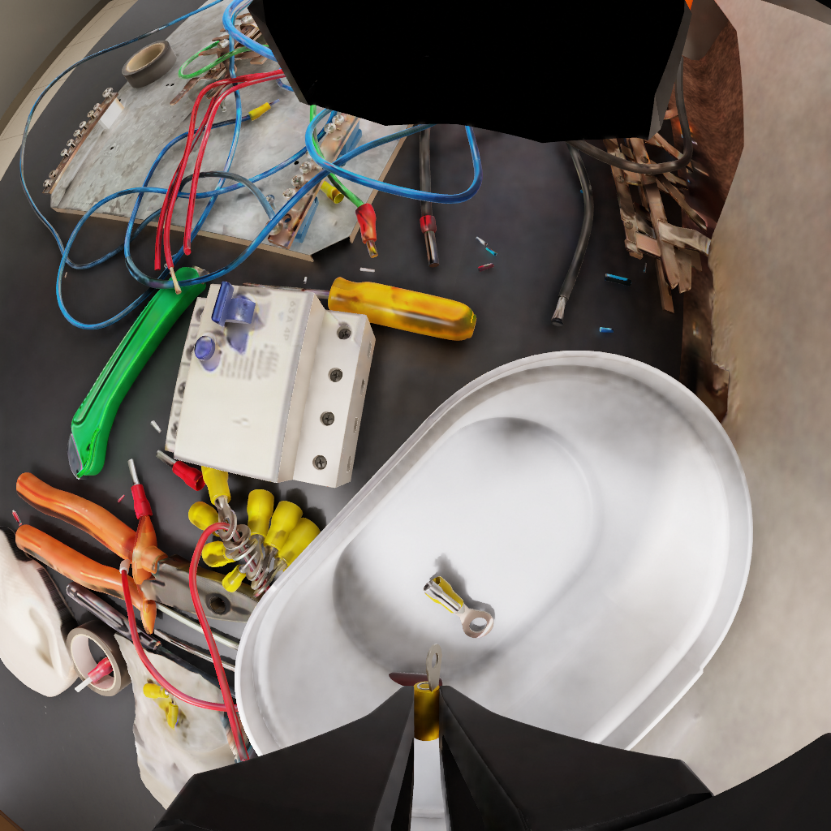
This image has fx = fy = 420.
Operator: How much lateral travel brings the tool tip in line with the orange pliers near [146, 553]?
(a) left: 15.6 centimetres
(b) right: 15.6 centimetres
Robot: a
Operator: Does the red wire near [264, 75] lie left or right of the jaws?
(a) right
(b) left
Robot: b
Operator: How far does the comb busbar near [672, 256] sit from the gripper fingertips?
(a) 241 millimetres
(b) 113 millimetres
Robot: a
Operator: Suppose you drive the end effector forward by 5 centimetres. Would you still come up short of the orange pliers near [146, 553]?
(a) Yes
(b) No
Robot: a
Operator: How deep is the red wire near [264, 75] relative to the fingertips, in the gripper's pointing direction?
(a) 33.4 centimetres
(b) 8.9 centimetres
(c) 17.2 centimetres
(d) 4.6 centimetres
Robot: b
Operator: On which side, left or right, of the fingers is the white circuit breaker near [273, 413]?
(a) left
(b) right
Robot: a
